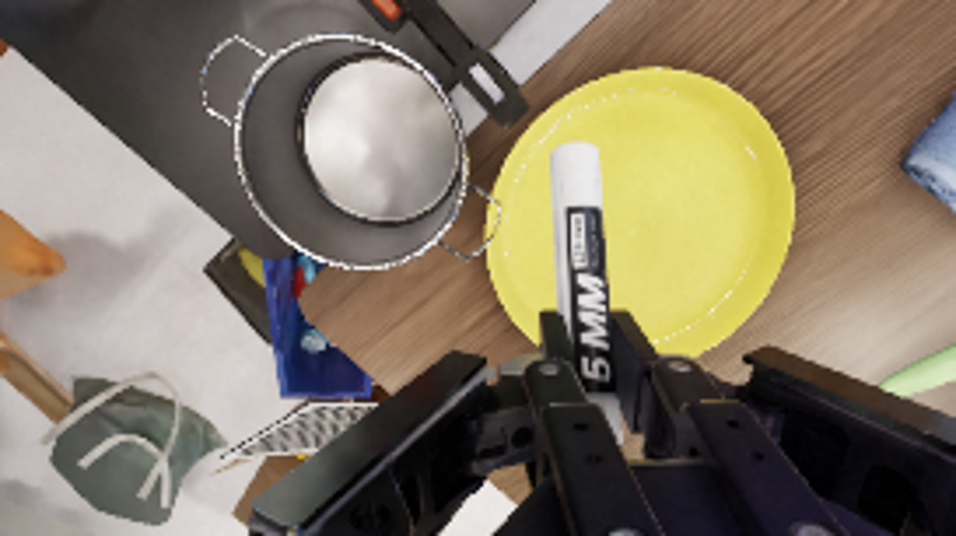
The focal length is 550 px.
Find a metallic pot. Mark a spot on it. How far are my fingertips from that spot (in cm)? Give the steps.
Where the fingertips would meet: pixel (585, 338), depth ≈ 17.3 cm
Metallic pot: pixel (379, 159), depth ≈ 29.3 cm
Forward = object depth - fingertip depth = 29.3 - 17.3 = 12.0 cm
Right of the fingertips ≈ -9.2 cm
Down from the fingertips ≈ -9.2 cm
Distance = √(forward² + right² + down²) = √(12.0² + (-9.2)² + (-9.2)²) = 17.7 cm
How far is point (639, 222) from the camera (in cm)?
33.8
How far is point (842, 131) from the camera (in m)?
0.326
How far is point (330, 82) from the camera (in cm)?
27.7
